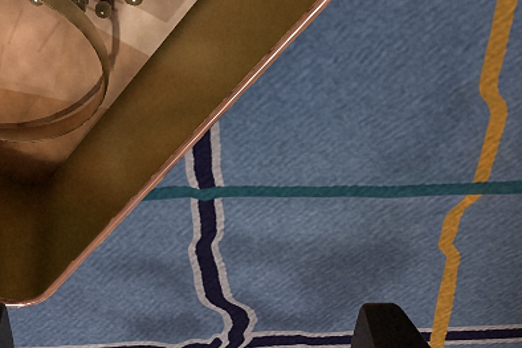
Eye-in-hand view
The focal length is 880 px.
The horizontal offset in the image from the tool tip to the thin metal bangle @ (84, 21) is 2 cm left.
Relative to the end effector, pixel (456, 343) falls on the right.
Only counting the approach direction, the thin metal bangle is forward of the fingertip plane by 12 cm.
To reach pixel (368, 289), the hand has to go right.
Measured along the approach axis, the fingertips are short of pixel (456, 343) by 12 cm.
